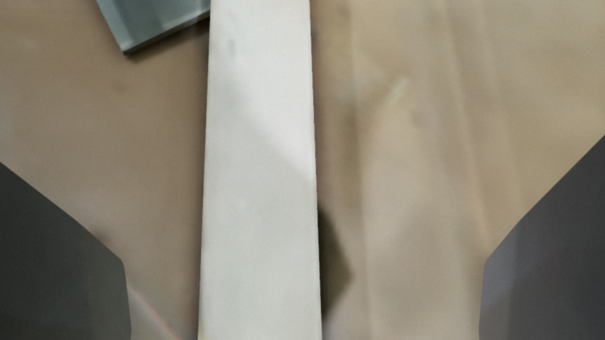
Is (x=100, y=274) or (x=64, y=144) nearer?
(x=100, y=274)

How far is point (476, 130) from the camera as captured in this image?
0.487ft

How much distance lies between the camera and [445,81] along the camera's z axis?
0.504 feet

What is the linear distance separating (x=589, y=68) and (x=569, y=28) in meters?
0.01

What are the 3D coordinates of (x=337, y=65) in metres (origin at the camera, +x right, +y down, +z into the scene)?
(0.008, -0.022, 0.156)

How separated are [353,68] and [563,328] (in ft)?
0.32

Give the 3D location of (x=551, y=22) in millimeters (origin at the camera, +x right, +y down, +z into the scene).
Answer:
(55, -33, 159)

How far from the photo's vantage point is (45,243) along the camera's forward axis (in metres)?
0.07

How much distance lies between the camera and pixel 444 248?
0.14 meters

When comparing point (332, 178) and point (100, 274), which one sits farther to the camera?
point (332, 178)

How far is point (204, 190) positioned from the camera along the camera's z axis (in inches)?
5.34

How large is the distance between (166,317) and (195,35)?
0.06 m

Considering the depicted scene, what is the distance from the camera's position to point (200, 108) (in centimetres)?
15.3

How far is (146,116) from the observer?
0.15 meters

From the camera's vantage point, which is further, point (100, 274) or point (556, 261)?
point (100, 274)

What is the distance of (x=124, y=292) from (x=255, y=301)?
0.112ft

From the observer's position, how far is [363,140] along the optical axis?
0.15m
